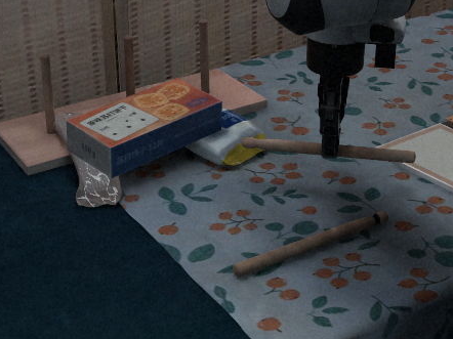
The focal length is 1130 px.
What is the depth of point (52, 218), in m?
1.475
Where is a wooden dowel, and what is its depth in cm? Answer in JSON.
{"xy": [387, 154], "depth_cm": 151.0}
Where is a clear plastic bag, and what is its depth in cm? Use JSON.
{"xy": [94, 180], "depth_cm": 151.4}
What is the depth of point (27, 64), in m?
1.830
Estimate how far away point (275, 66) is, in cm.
193.2
